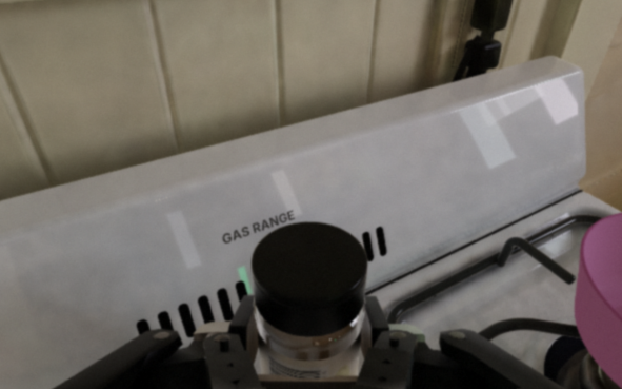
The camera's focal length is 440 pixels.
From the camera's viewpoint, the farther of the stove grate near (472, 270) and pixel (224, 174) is the stove grate near (472, 270).
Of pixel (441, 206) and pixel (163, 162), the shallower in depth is pixel (163, 162).
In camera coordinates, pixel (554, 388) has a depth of 4.4 inches.
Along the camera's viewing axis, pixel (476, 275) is 12.8 inches out.
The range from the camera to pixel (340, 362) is 6.8 inches.
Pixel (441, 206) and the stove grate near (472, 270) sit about 2.0 inches from each other.
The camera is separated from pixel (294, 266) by 6.4 inches.
